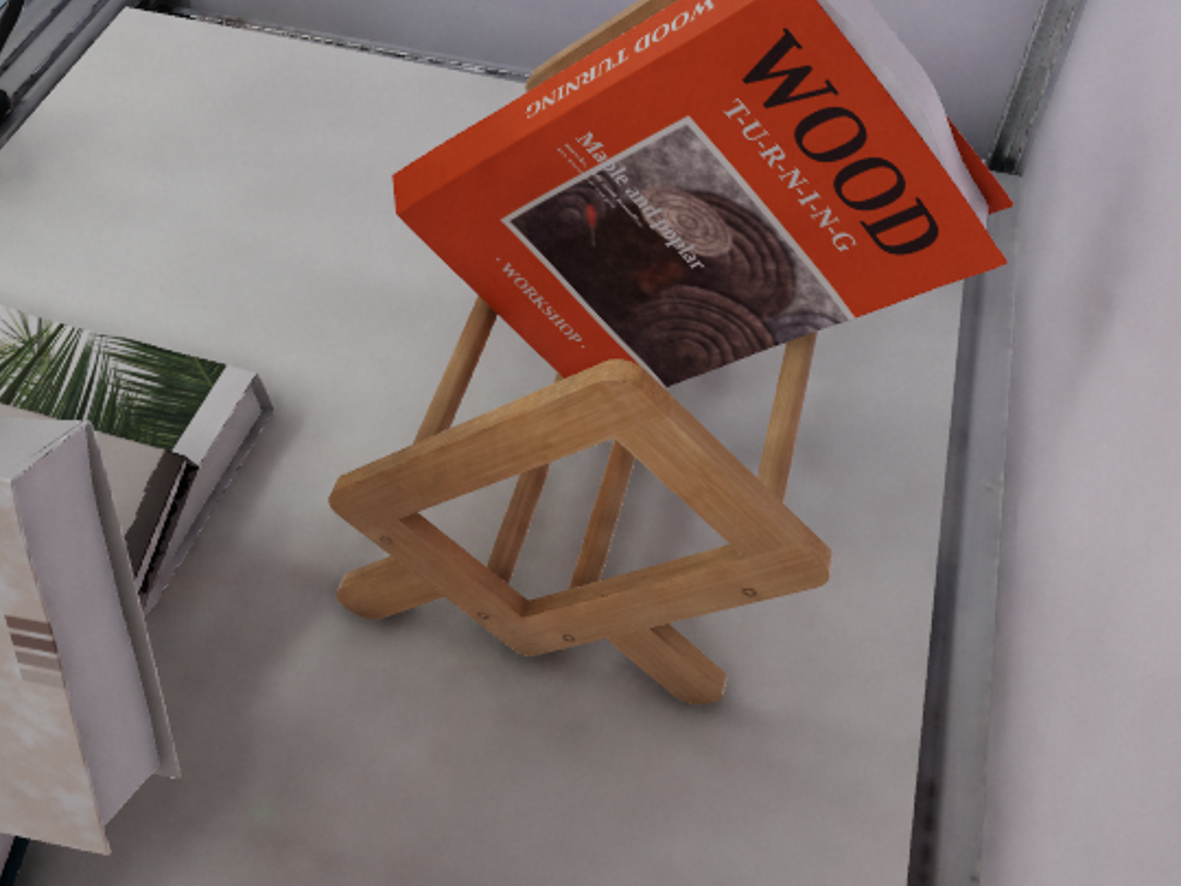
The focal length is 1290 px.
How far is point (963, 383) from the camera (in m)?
0.855
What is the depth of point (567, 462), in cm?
78.0
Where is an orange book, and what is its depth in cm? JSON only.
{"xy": [683, 165], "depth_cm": 61.8}
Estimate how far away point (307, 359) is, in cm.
82.9
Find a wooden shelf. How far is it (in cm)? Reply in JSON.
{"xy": [759, 534], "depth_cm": 55.1}
